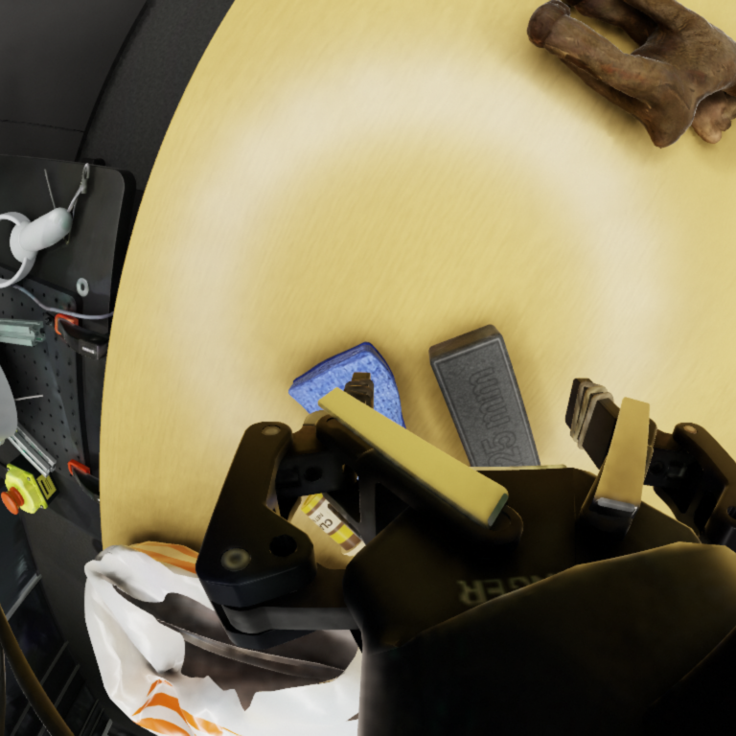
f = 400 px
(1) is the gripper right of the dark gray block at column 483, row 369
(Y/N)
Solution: N
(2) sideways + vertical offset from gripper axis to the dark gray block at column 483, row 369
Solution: 2.4 centimetres to the right and 2.4 centimetres down
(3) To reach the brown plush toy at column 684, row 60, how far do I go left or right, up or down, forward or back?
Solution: 14.4 centimetres to the right, 19.1 centimetres up and 4.8 centimetres forward
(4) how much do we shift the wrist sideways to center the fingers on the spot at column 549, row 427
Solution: 9.0 centimetres to the right
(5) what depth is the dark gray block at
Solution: 24.9 centimetres
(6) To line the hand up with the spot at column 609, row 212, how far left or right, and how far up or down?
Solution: 11.6 centimetres to the right and 8.3 centimetres up
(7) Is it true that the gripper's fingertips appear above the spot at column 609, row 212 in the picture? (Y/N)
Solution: N
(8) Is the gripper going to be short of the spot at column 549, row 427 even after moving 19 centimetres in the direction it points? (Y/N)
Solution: N
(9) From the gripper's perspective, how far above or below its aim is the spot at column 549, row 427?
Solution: 8.5 centimetres down
